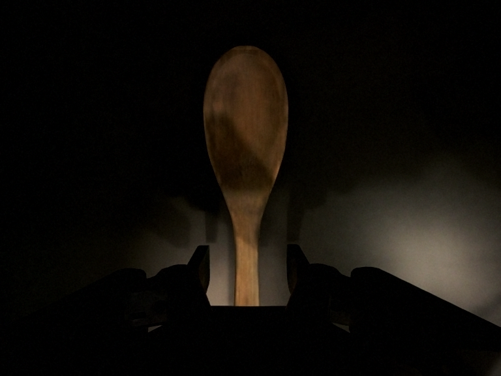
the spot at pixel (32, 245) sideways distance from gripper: Left by 136mm.
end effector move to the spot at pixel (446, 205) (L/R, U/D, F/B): Right by 122mm, up by 30mm, forward by 17mm.
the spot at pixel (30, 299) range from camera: 201mm.
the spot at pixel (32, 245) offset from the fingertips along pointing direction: 16mm.
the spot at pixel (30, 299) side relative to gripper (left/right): Left.
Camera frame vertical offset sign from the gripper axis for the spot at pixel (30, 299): Down.
